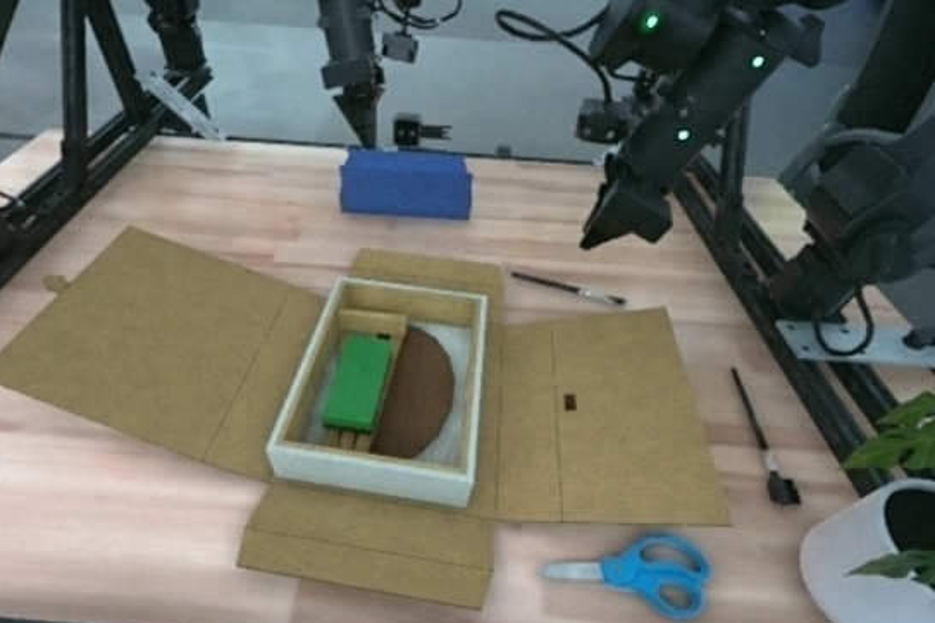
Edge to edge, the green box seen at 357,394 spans 4.5 cm.
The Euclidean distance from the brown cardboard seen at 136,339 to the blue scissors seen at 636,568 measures 43.6 cm.
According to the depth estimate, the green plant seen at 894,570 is 22.0 cm from the camera.
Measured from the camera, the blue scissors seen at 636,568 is 32.7 cm away.
